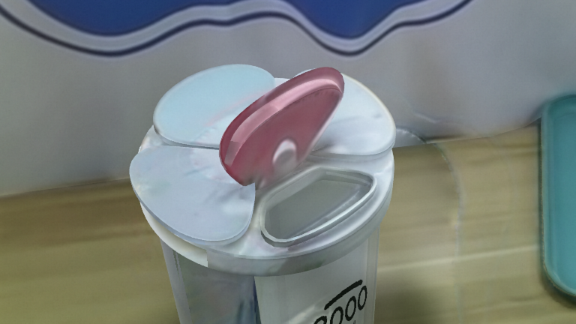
Operator: Distance between the spot at <195, 180> and the spot at <549, 253> please
Options: 307 millimeters | 435 millimeters | 616 millimeters
Robot: 307 millimeters
Operator: Determine whether the spot at <280, 186> is positioned at a distance of less than 400 millimeters from the camera.
Options: No | Yes
Robot: No
Operator: Compare the depth of the spot at <549, 253> and the spot at <208, 191>. Which is farther?
Options: the spot at <208, 191> | the spot at <549, 253>
Robot: the spot at <549, 253>
Operator: How long would a straight line from the spot at <329, 115> to the spot at <280, 186> be?
Options: 44 millimeters | 69 millimeters
Robot: 44 millimeters
Operator: Tell me the distance from the viewpoint to the spot at <329, 115>.
Options: 260 millimeters | 129 millimeters | 64 millimeters | 522 millimeters
Robot: 522 millimeters
Operator: Please report the distance between the lens and the spot at <367, 183>.
Options: 249 millimeters | 532 millimeters
Robot: 532 millimeters
